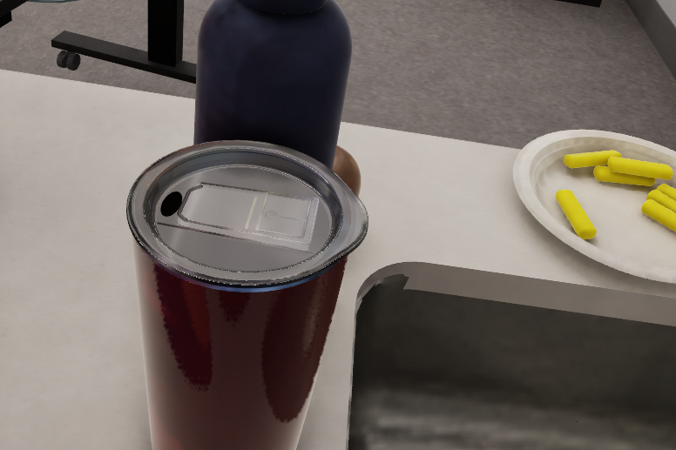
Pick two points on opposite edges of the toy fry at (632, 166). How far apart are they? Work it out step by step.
True span ~ 5.2 cm
Edges: (607, 163), (673, 173)
Span in the image = sqrt((673 - 607)**2 + (173 - 163)**2) = 67 px
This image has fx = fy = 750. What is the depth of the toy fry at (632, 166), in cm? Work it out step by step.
Depth = focal length * true span / span in the image = 750 * 5.2 / 67 = 58.2 cm
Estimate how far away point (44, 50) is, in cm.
229.6
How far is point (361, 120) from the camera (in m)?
2.244
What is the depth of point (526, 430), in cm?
56.3
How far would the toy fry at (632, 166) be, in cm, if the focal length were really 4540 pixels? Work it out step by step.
Depth = focal length * true span / span in the image = 4540 * 5.2 / 67 = 352.4 cm
